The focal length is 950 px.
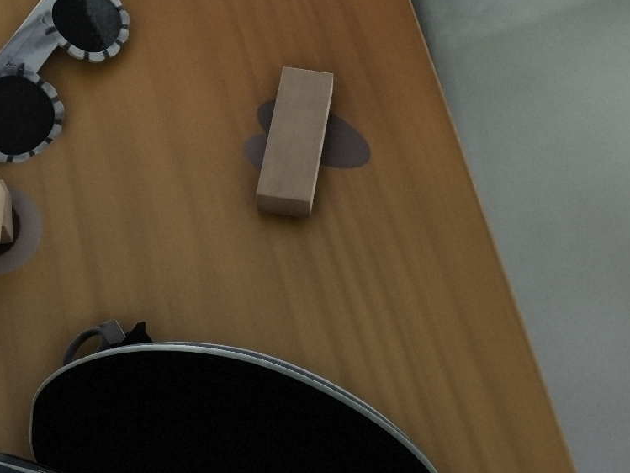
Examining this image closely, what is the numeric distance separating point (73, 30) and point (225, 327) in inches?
6.76

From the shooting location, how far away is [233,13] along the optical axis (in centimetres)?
50.4

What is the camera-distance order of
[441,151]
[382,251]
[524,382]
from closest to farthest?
[524,382]
[382,251]
[441,151]

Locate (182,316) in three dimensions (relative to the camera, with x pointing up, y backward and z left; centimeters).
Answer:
(-3.5, -41.8, 5.8)

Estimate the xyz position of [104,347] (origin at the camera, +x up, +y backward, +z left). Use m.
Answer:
(-0.046, -0.396, 0.087)

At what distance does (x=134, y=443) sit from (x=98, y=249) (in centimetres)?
9.4

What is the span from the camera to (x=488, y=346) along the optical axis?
414mm

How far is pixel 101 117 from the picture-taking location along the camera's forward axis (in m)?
0.470

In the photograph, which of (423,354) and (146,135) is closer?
(423,354)

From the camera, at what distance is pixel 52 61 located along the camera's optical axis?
0.486 metres

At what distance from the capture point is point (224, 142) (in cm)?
46.4

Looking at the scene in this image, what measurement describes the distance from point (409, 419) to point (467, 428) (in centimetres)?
2.5

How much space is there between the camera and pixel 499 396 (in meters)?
0.402

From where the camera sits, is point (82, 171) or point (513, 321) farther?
point (82, 171)

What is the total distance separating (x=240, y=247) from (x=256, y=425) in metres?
0.086

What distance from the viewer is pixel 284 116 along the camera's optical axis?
45.4cm

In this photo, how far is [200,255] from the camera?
43.3 centimetres
